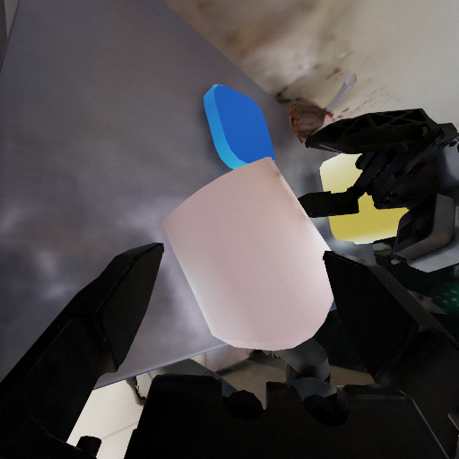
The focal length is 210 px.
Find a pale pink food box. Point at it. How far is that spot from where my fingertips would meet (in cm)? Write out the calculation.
Where the fingertips would meet: at (245, 250), depth ≈ 10.9 cm
Pale pink food box: at (266, 246), depth ≈ 12.9 cm
Forward = object depth − fingertip depth = 12.9 − 10.9 = 2.0 cm
Right of the fingertips ≈ 1.4 cm
Down from the fingertips ≈ 0.0 cm
Distance = √(forward² + right² + down²) = √(2.0² + 1.4² + 0.0²) = 2.4 cm
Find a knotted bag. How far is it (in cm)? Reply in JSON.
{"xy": [311, 114], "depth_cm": 37.2}
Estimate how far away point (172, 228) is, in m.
0.158
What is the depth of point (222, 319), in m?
0.156
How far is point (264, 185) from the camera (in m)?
0.146
